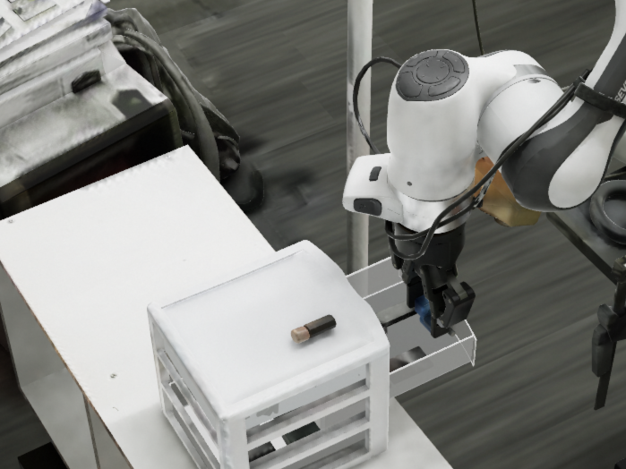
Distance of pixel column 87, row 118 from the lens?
roughly 8.7 feet
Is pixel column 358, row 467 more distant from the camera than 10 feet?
no
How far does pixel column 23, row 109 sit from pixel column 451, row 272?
roughly 4.0 feet
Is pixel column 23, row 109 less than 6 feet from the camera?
no
